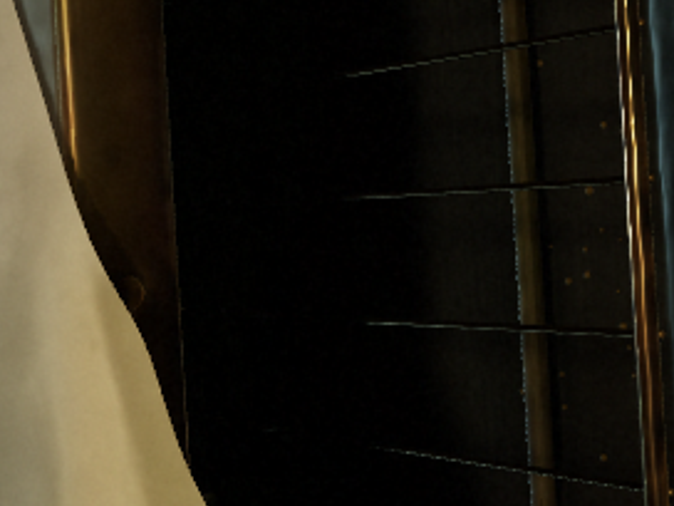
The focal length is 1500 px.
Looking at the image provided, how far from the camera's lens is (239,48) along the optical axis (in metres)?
0.479

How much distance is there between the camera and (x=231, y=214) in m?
0.488

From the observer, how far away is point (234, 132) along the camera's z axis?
1.588 feet

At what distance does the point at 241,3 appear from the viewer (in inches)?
18.76

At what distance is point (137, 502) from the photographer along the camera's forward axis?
0.200m

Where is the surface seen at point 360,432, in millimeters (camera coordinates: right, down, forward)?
(7, 53, 447)

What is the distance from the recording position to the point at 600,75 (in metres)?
0.371

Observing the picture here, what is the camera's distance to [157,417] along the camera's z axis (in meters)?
0.198

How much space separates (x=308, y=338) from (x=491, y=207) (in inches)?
3.44

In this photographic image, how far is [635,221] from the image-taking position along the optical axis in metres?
0.263

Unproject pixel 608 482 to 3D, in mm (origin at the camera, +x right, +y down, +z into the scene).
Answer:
(48, 41, 277)

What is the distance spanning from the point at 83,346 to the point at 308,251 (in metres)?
0.258

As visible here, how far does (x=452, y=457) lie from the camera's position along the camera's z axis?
0.311 m

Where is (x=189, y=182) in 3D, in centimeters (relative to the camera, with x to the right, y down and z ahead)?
(-4.8, -2.3, 48.3)
